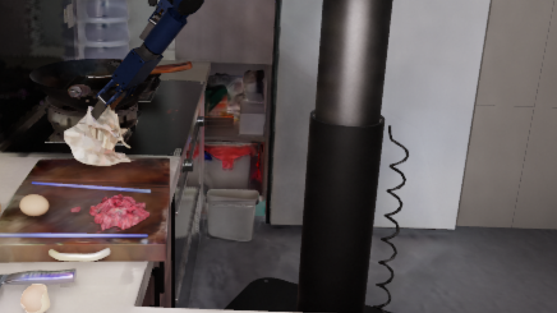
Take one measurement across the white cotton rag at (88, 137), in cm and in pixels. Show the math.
Actual size ≈ 13.5 cm
Opposite edges: (66, 142), (126, 130)
Apparent size = √((126 - 66)² + (142 - 130)²) = 61 px
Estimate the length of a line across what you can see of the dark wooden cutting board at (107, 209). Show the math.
Actual size ≈ 32.1 cm
Opposite edges: (4, 210), (169, 209)
Apparent size = √((169 - 4)² + (210 - 209)²) = 165 px
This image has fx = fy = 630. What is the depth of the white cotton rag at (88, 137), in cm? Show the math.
Depth = focal length · actual size / apparent size = 630 · 13.5 / 61 = 139.4 cm
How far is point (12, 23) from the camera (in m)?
1.738
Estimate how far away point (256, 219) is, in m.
3.115
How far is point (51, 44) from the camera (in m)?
2.097
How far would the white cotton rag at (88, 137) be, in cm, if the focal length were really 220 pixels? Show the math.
Depth = focal length · actual size / apparent size = 220 · 13.5 / 61 = 48.7 cm
